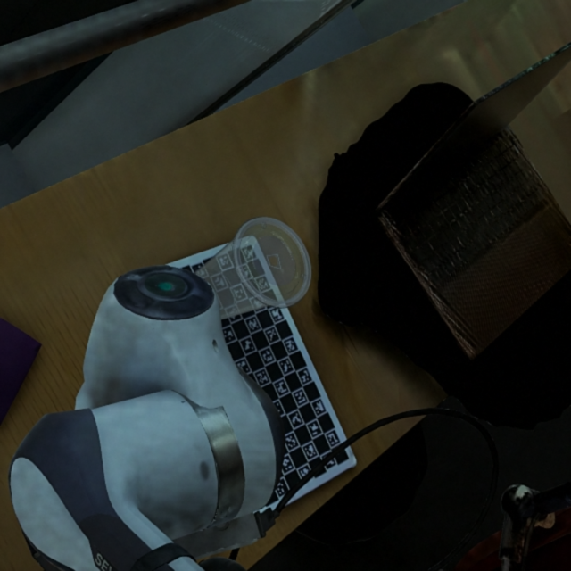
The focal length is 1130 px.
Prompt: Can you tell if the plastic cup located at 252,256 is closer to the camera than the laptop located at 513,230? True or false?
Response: true

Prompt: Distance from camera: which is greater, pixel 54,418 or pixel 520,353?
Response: pixel 520,353

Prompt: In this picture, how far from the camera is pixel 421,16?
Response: 2.59 m

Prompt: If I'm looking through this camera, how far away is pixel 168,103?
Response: 1.71 m

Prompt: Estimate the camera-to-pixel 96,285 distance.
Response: 1.21 m

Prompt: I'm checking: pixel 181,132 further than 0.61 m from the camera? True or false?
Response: true

